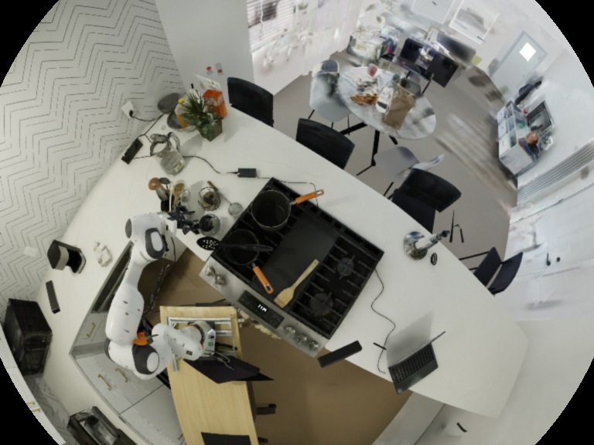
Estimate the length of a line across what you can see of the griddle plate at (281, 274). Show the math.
Physical size ≈ 49.2 cm
Edge pixels: (268, 298), (323, 222)
Size in pixels = √((323 - 268)² + (298 - 222)²) = 94 px
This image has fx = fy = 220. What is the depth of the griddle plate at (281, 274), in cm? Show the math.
Distance = focal length × physical size / size in pixels = 220 × 49.2 / 94 = 115.1 cm
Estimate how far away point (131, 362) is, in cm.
45.6
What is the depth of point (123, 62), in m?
0.85
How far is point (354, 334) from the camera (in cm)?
105.8
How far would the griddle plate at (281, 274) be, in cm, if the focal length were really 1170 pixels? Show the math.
Distance = focal length × physical size / size in pixels = 1170 × 49.2 / 94 = 612.4 cm
